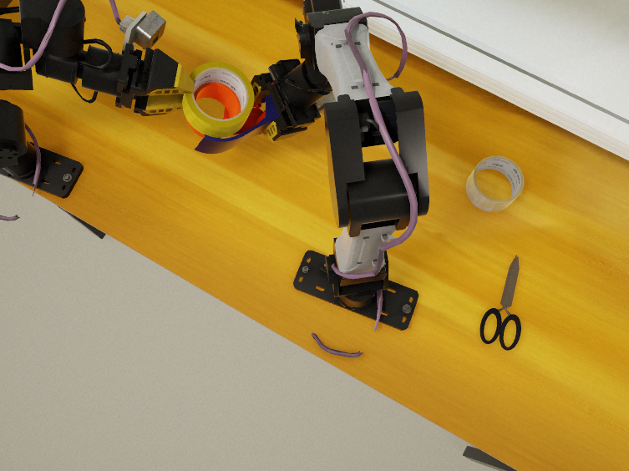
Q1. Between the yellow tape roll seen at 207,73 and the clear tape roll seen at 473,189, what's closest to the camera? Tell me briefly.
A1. That would be the yellow tape roll.

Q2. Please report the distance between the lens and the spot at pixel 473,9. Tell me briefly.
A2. Maybe 35.4 inches.

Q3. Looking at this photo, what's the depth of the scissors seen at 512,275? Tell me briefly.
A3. The camera is 36.3 inches from the scissors seen at 512,275.

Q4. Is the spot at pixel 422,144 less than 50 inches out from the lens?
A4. Yes.

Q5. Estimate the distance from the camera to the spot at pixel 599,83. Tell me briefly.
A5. 34.0 inches or so.

